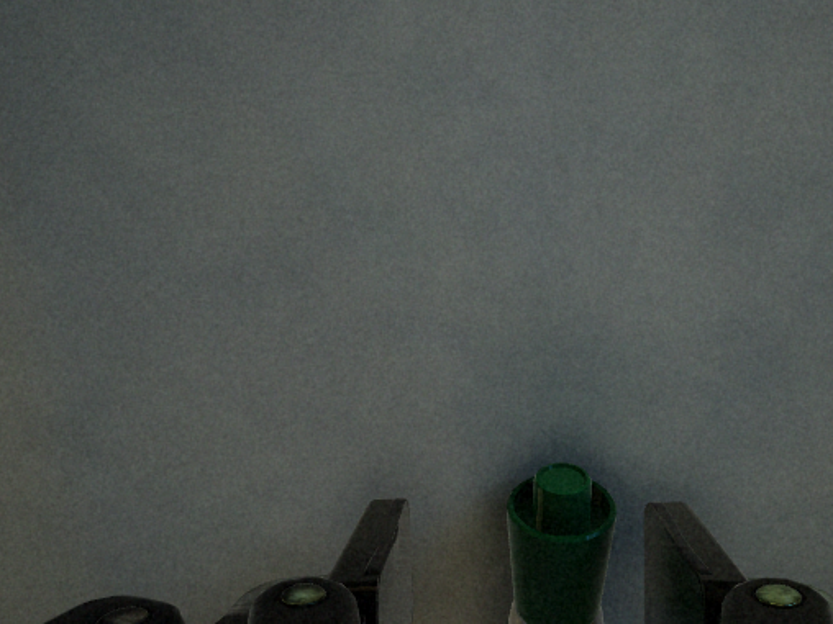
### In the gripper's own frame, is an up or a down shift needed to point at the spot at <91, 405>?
Up.

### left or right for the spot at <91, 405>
Left.

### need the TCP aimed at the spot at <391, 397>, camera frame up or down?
Up.

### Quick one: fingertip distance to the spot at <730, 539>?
4.2 cm.

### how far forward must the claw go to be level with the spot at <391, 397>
0.7 cm.

